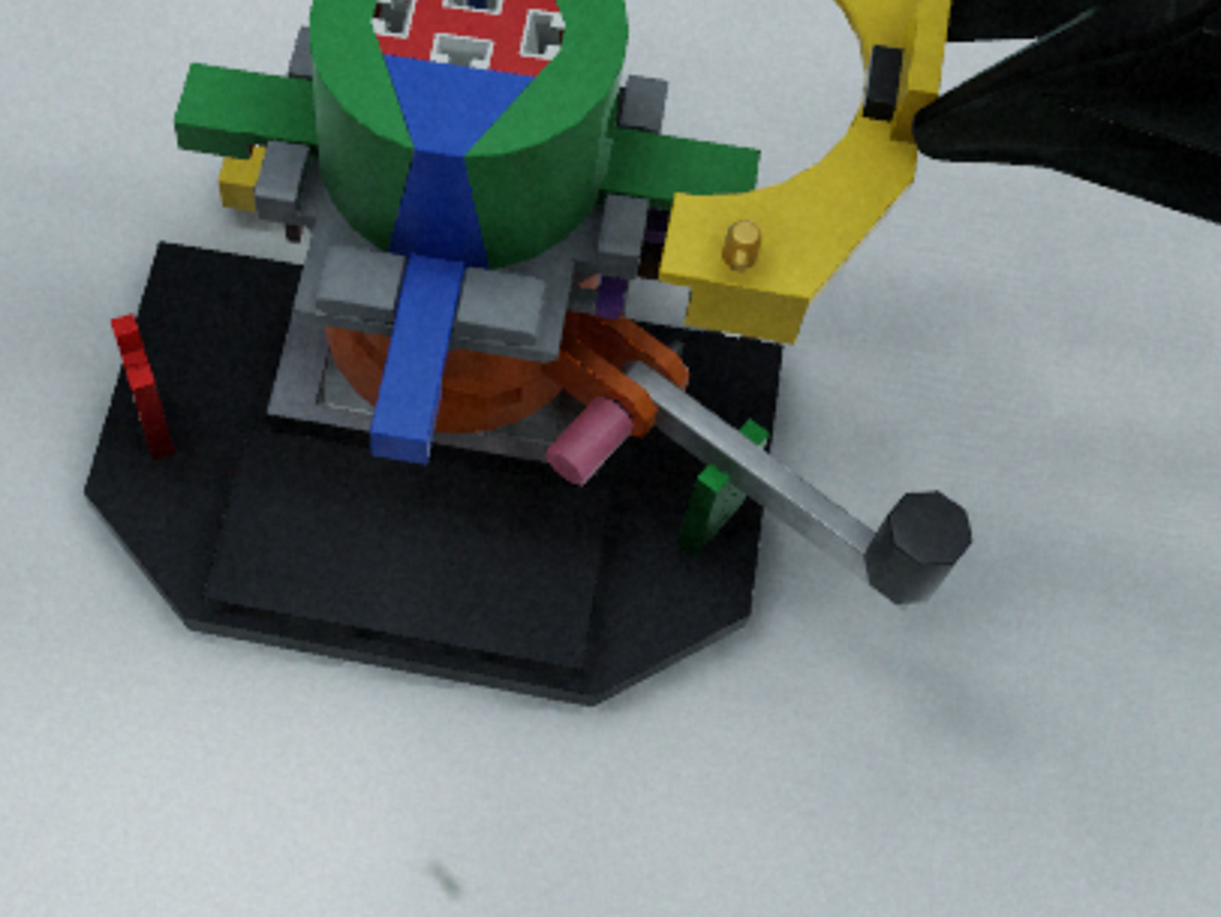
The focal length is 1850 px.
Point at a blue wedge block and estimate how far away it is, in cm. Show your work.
Location: (461, 118)
Edges: (400, 459), (458, 66)
Size in the image = sqrt((458 - 400)**2 + (459 - 66)**2) = 397 px
Actual size ~ 9.4 cm
Distance from the camera = focal length * actual size / size in the image = 1850 * 9.4 / 397 = 43.8 cm
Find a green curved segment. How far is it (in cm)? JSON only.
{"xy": [566, 160], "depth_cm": 44.0}
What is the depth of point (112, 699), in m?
0.539
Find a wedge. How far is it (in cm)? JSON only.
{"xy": [464, 37], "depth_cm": 44.0}
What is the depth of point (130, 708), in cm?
53.7
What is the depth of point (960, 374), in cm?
57.9
